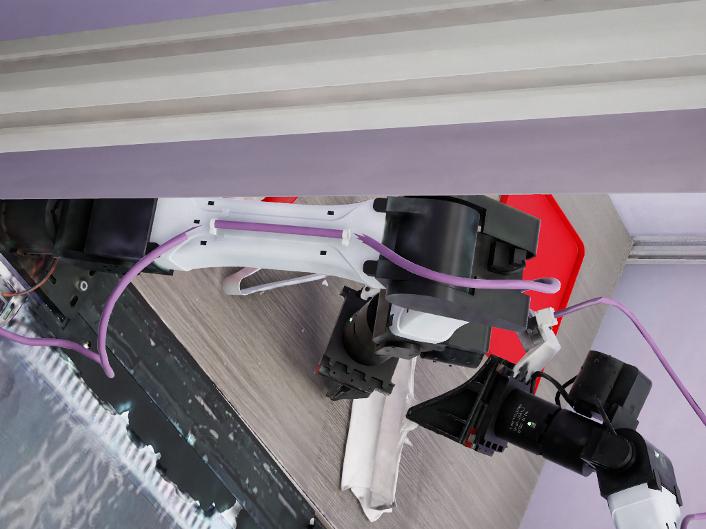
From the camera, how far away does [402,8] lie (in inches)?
25.90

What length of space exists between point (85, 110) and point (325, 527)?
1088 mm

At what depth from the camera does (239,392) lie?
5.471 feet

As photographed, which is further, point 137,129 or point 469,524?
point 469,524

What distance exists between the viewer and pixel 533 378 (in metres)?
1.742

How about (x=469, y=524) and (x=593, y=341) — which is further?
(x=593, y=341)

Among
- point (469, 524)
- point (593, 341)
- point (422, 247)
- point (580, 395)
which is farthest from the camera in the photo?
point (593, 341)

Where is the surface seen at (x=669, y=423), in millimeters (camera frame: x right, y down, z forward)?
(414, 208, 2167)

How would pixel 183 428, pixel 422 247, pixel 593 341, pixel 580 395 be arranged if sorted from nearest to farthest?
pixel 422 247
pixel 183 428
pixel 580 395
pixel 593 341

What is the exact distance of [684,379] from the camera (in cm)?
220.6

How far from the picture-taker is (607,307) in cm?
229.3

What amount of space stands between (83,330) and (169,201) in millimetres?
208

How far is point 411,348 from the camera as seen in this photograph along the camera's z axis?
1517 mm

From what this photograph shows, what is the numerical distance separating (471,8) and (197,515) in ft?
3.446

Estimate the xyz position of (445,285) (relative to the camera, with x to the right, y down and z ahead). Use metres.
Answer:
(0.070, 0.016, 1.259)

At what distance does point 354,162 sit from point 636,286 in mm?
1694

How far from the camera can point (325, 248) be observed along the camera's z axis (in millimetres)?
1293

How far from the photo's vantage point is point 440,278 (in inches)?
47.83

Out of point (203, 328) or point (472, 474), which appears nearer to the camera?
point (203, 328)

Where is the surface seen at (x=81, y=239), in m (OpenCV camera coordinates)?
(-0.226, -0.021, 1.375)

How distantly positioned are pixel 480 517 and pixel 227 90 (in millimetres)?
1401

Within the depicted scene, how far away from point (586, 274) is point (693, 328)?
0.546ft

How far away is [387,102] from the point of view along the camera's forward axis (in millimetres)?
665
